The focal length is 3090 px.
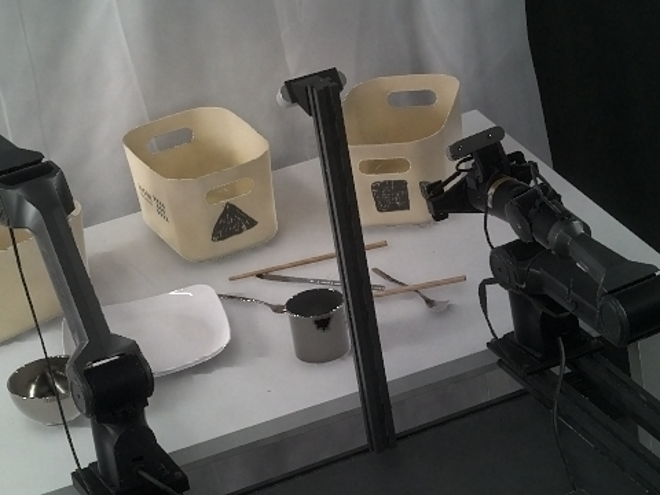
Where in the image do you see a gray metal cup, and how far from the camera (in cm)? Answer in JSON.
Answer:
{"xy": [323, 327], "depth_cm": 420.9}

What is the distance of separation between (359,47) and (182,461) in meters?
1.037

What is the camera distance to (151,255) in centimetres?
462.9

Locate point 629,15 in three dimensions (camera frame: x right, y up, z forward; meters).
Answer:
(0.498, 0.386, 5.146)

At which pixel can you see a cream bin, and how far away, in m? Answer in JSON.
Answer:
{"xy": [175, 186], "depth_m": 4.512}

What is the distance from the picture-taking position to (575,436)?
4.003 meters

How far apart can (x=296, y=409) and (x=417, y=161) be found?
544mm

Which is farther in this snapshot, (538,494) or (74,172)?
(74,172)

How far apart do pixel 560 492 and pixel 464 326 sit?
0.448 meters

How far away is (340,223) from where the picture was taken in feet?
12.779

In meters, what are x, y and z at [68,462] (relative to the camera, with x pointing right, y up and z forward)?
(-0.347, -0.285, 4.093)

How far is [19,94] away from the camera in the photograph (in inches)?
185.41

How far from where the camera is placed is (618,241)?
4.433 metres

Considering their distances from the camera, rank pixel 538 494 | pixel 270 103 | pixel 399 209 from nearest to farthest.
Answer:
1. pixel 538 494
2. pixel 399 209
3. pixel 270 103

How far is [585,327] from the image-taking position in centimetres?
424.8

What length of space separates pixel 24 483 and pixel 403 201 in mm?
804

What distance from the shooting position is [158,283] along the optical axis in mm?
4537

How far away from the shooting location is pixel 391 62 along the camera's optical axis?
493.7cm

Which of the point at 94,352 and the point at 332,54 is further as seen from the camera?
the point at 332,54

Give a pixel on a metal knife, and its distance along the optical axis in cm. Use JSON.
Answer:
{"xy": [283, 279], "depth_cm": 447.6}
